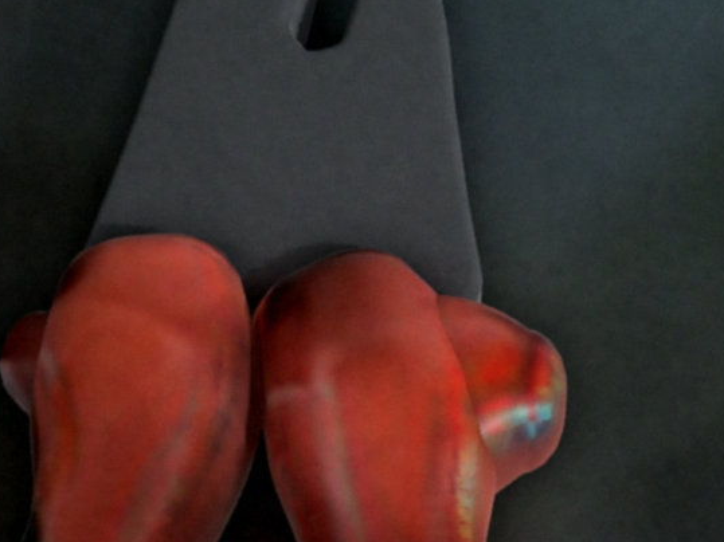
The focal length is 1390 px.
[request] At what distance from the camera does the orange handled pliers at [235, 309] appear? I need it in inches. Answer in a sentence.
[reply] Relative to the camera, the orange handled pliers at [235, 309] sits at a depth of 4.8 in.
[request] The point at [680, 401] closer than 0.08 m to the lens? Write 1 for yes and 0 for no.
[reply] 0
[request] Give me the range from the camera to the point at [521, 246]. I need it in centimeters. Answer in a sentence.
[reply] Looking through the camera, the point at [521, 246] is about 15.2 cm away.
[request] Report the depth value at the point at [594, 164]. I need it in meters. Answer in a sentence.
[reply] In this image, the depth of the point at [594, 164] is roughly 0.157 m.
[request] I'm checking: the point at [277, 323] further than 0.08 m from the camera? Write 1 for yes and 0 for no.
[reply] 1
